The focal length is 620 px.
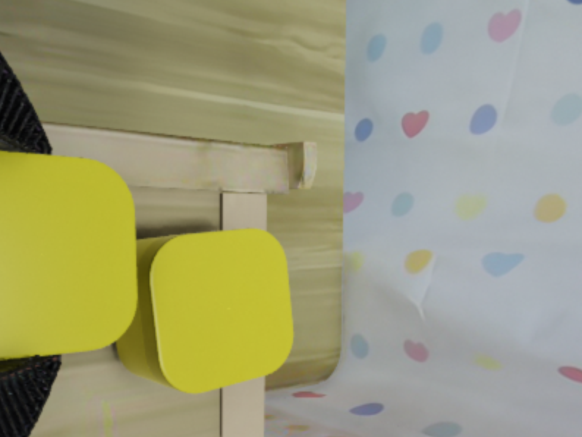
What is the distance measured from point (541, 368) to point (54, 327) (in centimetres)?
39.7

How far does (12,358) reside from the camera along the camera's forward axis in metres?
0.163

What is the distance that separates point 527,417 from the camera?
1.452ft

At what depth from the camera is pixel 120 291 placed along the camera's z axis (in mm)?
184

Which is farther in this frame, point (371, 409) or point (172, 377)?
point (371, 409)

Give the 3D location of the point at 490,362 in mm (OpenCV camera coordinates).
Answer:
(165, 121, 504)

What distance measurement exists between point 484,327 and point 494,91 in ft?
0.930

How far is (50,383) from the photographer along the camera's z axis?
17.3cm

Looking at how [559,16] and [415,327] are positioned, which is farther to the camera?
[559,16]

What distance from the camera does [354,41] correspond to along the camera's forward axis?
2.757 feet

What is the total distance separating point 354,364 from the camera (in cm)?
65.5

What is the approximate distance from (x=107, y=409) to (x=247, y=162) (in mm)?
117

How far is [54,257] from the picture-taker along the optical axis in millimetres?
173

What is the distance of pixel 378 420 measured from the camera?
0.509 metres

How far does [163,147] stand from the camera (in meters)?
0.249

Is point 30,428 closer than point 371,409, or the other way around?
point 30,428

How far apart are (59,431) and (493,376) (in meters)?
0.371

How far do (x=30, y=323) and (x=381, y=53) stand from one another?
704mm

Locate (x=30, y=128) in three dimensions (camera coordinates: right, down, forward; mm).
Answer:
(-71, -24, 173)

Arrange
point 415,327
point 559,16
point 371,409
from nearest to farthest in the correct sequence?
point 371,409
point 415,327
point 559,16

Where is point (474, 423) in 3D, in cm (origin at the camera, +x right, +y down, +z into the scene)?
(14.2, 15.9, 46.8)

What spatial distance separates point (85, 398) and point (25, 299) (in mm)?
71

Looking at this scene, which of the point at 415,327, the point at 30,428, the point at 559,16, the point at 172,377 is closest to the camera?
the point at 30,428
